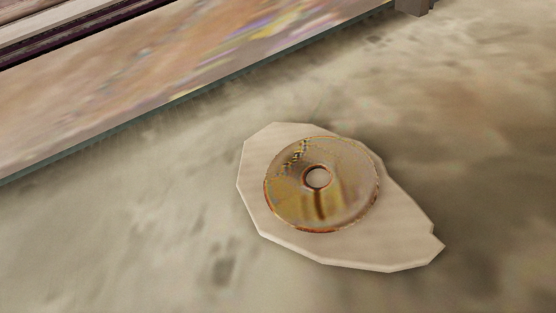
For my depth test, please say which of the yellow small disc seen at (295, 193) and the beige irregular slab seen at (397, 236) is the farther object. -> The yellow small disc.
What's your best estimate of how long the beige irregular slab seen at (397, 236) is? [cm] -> 12.1 centimetres.
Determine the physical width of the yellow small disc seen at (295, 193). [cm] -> 7.0 centimetres.
